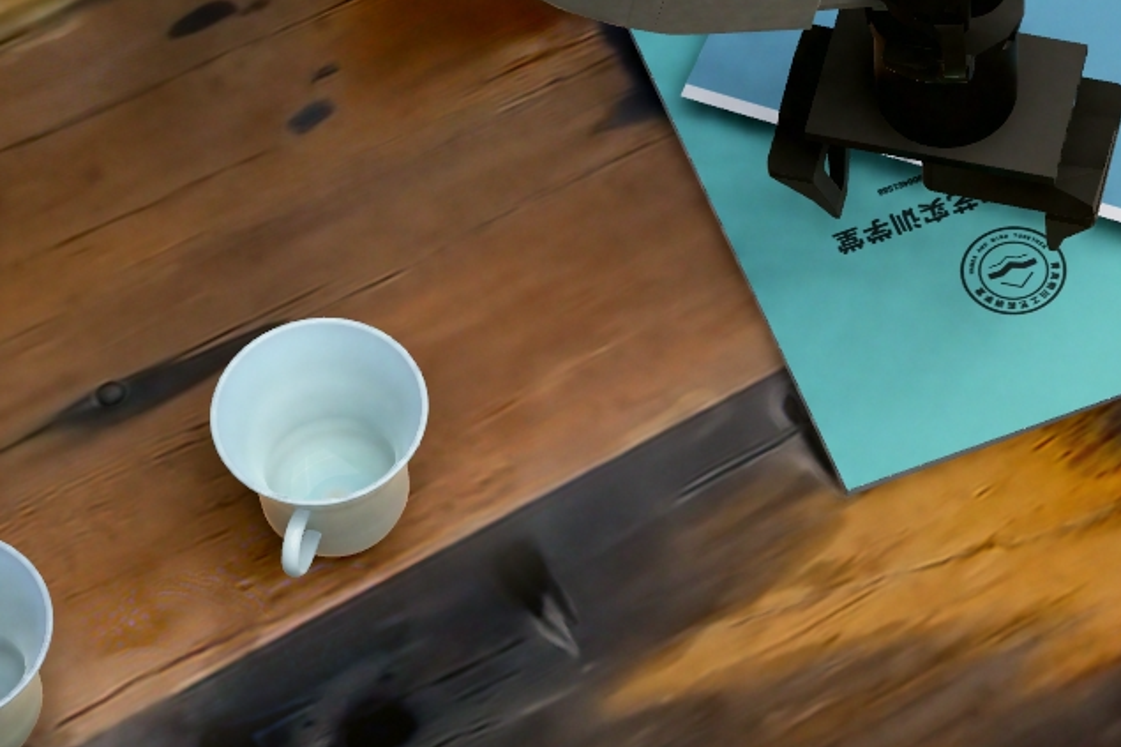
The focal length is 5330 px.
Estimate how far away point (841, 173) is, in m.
2.218
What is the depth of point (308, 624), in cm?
218.1
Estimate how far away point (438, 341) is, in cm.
224.9
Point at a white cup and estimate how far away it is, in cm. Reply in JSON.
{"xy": [308, 465], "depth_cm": 221.2}
